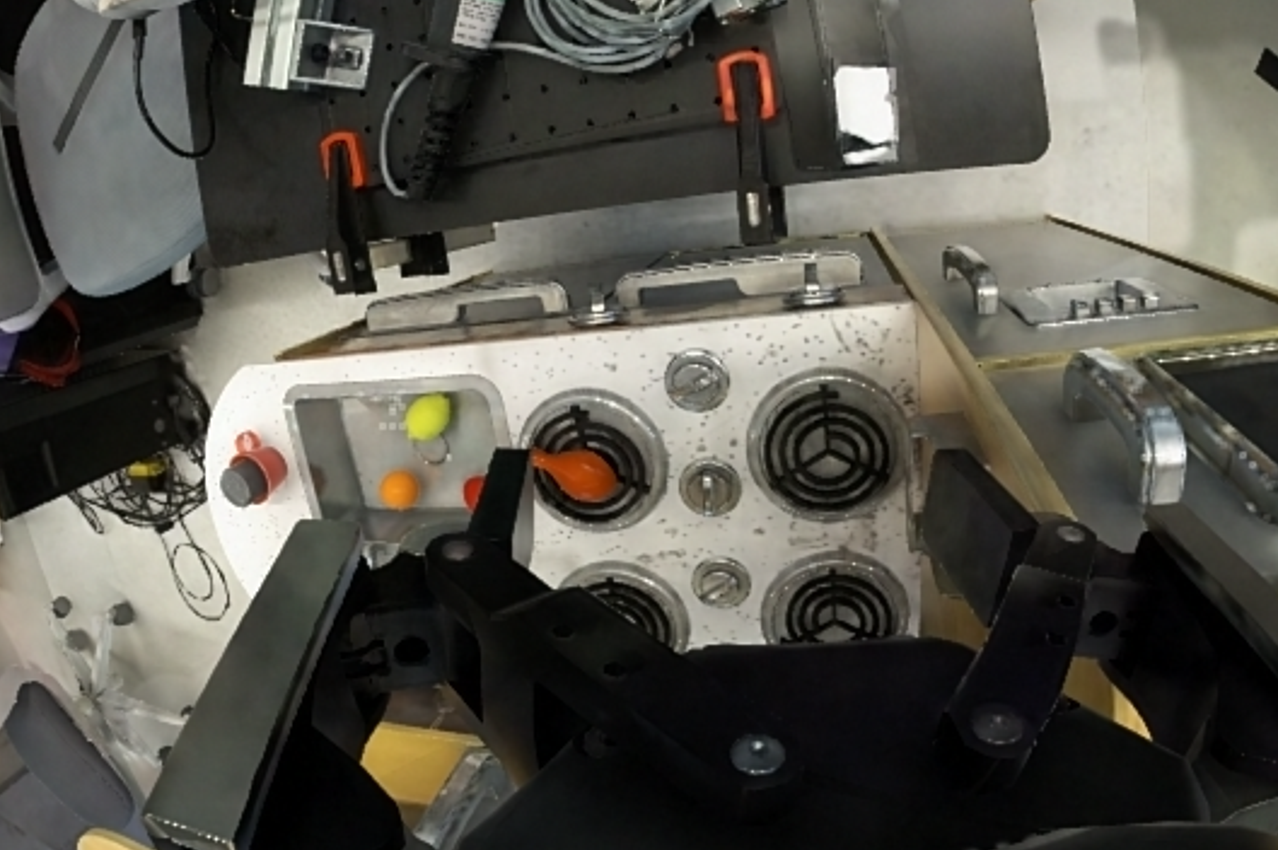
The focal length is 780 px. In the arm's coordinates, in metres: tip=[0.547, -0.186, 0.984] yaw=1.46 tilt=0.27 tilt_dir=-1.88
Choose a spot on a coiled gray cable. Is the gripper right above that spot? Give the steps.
Coiled gray cable: pixel (636, 30)
Spot straight below the gripper: (803, 192)
Gap right in the picture: about -0.075 m
Gap up in the picture: about 0.124 m
Picture right, in the arm's axes = (cos(yaw), sin(yaw)) = (cos(1.46), sin(1.46)) = (0.111, 0.994)
Picture up, in the arm's axes = (-sin(yaw), cos(yaw)) = (-0.994, 0.111)
Move = gap right * picture right + gap up * picture up = -0.075 * (0.111, 0.994) + 0.124 * (-0.994, 0.111) = (-0.132, -0.061) m
Target = tip + move = (0.547, -0.186) + (-0.132, -0.061) = (0.415, -0.247) m
Length of the move = sqrt((-0.132)^2 + (-0.061)^2) = 0.145 m
Lined up (within 0.02 m)? 0.145 >= 0.02, so no
